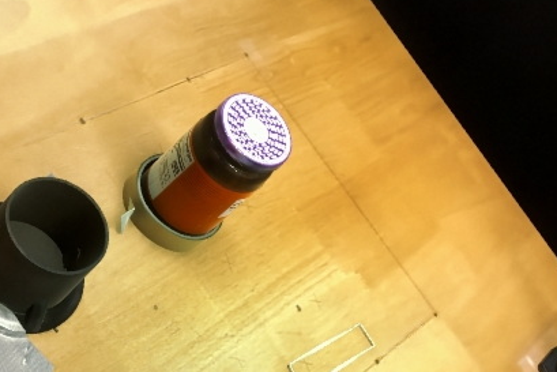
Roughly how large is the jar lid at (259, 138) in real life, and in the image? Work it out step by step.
Actual size ≈ 6.5 cm
Endpoints: (222, 102), (283, 162)
Size in pixels = √((283 − 222)² + (162 − 102)²) = 86 px
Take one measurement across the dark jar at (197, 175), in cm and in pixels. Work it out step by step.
Actual size ≈ 7.0 cm
Endpoints: (171, 147), (231, 213)
Size in pixels = √((231 − 171)² + (213 − 147)²) = 89 px
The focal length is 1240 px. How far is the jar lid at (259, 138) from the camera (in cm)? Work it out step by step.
Depth = focal length × actual size / size in pixels = 1240 × 6.5 / 86 = 93.7 cm
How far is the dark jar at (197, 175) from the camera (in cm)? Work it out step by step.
Depth = focal length × actual size / size in pixels = 1240 × 7.0 / 89 = 97.5 cm
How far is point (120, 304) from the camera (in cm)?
94.7
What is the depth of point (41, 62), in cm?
103.2
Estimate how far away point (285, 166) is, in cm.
114.2
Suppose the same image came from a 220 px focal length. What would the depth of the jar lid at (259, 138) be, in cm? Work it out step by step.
Depth = focal length × actual size / size in pixels = 220 × 6.5 / 86 = 16.6 cm
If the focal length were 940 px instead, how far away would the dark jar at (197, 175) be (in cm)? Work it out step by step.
Depth = focal length × actual size / size in pixels = 940 × 7.0 / 89 = 73.9 cm
